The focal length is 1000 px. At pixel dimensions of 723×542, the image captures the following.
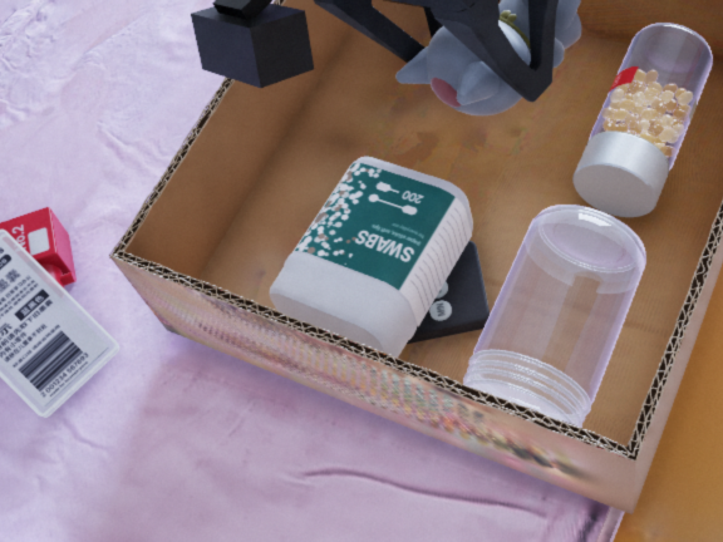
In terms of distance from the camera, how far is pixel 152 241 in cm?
46.7

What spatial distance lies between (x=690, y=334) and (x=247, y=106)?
0.246m

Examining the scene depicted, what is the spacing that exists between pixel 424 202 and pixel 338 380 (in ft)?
0.289

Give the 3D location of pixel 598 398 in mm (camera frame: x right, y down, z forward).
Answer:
(103, 55, 432)

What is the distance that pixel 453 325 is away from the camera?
18.01 inches

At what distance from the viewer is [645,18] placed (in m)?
0.515

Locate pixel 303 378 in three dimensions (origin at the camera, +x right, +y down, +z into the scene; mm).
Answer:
(-27, 50, 466)

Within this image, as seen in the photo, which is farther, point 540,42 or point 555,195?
point 555,195

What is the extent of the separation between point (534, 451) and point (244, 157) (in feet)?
0.731

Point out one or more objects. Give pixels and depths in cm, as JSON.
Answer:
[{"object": "white plastic case", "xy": [43, 328], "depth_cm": 50.2}, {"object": "clear bottle", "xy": [663, 116], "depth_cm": 45.8}, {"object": "white green swab container", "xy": [367, 208], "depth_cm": 45.2}, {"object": "clear plastic jar", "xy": [560, 270], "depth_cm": 40.9}]

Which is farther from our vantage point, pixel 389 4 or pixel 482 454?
pixel 389 4

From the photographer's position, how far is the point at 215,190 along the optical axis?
505 millimetres

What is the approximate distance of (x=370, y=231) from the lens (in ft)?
1.459

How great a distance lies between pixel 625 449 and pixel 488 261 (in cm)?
14.7

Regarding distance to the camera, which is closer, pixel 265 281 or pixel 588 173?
pixel 588 173

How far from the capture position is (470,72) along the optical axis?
426 millimetres

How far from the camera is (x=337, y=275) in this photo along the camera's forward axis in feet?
1.429

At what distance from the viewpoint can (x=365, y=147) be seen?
0.537 meters
